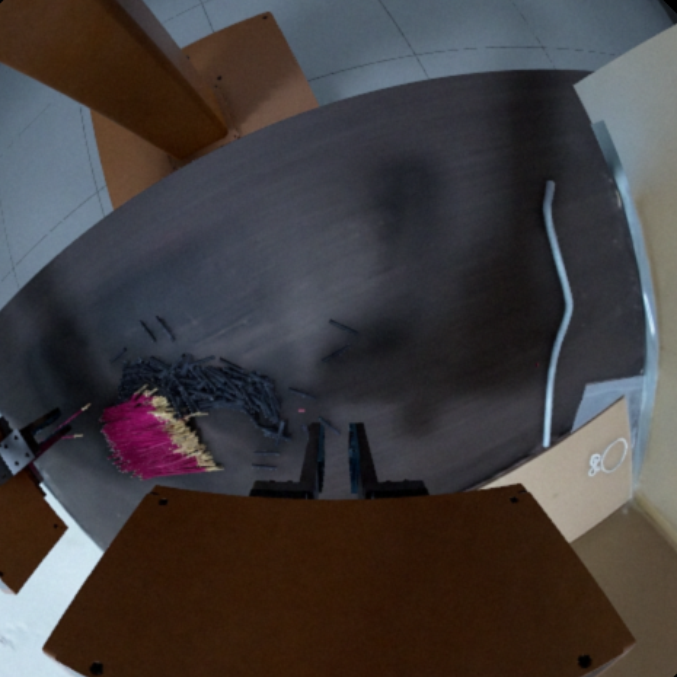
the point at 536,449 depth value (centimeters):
27.9
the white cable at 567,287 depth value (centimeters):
23.2
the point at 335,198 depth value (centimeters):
22.6
